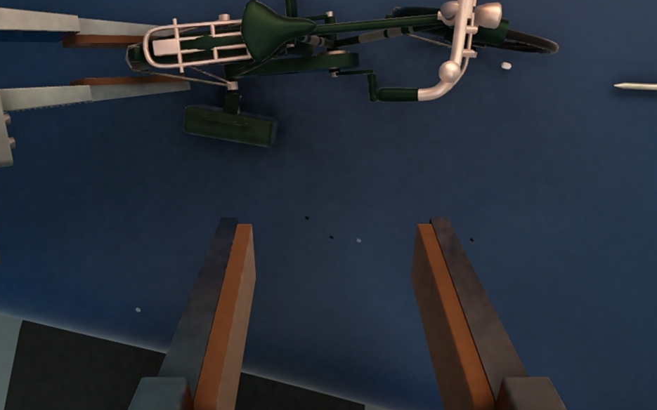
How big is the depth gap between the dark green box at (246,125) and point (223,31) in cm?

5.0 centimeters

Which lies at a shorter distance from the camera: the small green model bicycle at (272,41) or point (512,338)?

the small green model bicycle at (272,41)

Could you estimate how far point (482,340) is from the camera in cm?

8.1 centimeters

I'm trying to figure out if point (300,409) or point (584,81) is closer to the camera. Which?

point (584,81)

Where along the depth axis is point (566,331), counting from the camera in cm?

29.3 centimeters

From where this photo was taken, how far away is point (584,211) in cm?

28.1 centimeters

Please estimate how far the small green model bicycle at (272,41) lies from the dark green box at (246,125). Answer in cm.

7.2 centimeters

